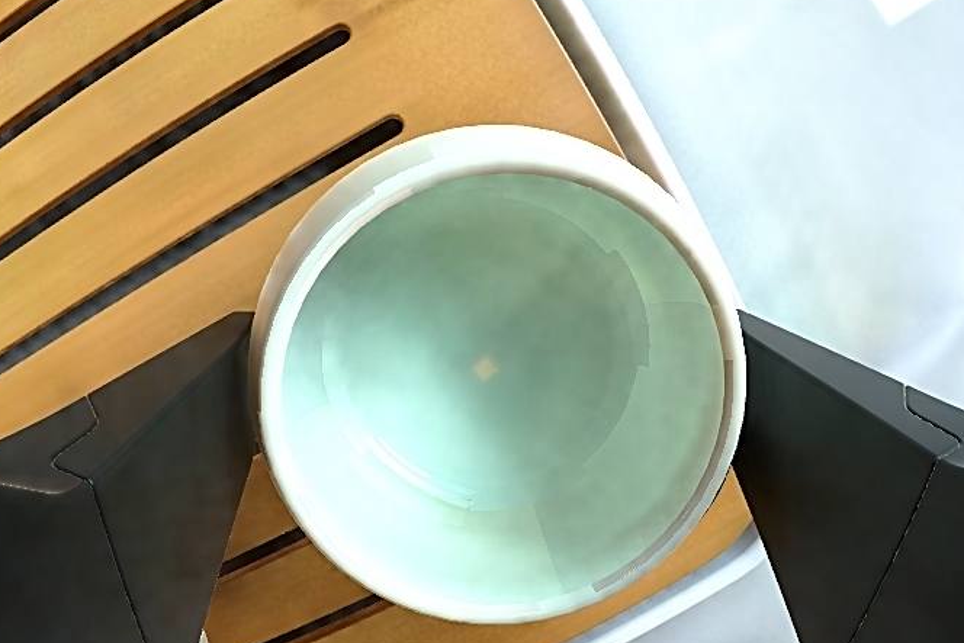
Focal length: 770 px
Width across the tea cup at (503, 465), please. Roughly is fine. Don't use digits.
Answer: Six centimetres
